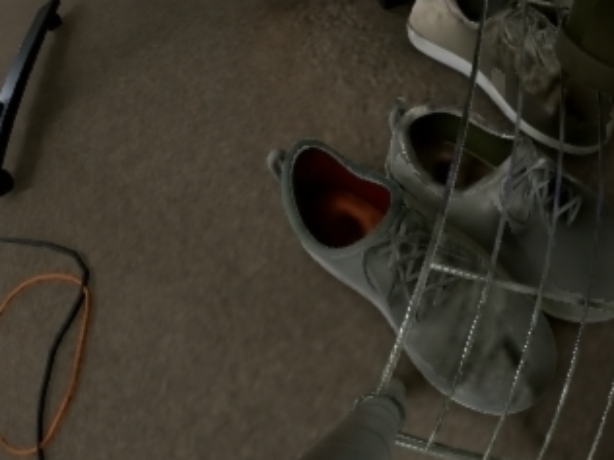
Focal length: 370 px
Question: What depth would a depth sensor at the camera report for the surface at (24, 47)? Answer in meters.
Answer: 0.658 m.

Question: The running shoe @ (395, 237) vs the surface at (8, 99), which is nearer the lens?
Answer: The running shoe @ (395, 237).

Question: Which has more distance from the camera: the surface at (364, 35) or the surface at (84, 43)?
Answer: The surface at (84, 43).

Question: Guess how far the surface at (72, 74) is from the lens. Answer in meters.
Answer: 0.645 m.

